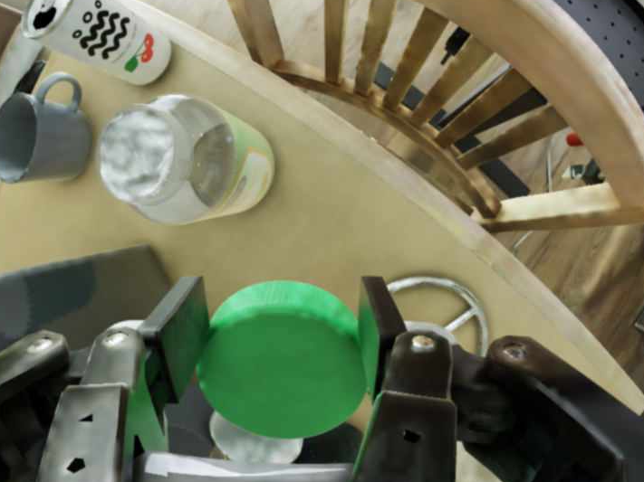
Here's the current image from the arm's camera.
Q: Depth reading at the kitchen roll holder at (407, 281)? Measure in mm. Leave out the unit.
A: 297
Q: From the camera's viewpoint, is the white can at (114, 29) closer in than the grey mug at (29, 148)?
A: yes
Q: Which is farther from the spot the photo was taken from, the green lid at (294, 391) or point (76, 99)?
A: point (76, 99)
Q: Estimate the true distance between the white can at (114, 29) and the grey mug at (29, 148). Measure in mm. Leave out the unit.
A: 199
